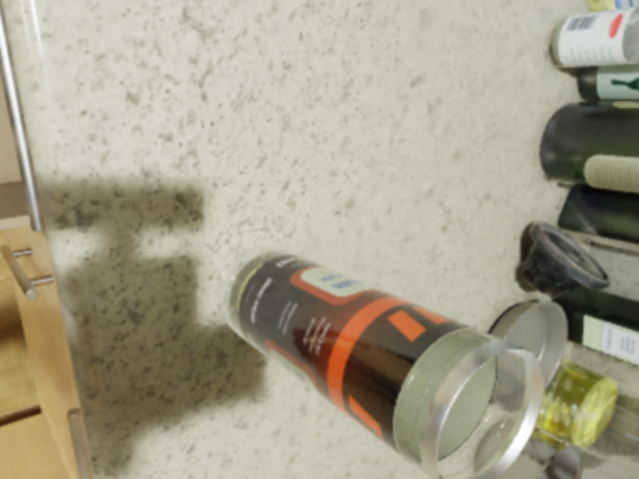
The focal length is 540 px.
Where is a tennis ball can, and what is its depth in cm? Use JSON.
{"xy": [393, 346], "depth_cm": 25.7}
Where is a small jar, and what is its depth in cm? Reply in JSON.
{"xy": [631, 41], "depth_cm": 45.5}
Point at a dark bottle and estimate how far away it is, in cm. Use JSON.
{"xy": [587, 314], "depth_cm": 60.8}
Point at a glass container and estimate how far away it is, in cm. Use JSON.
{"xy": [606, 415], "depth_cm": 59.5}
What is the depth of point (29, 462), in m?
0.999
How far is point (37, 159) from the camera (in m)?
0.325
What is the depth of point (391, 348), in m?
0.257
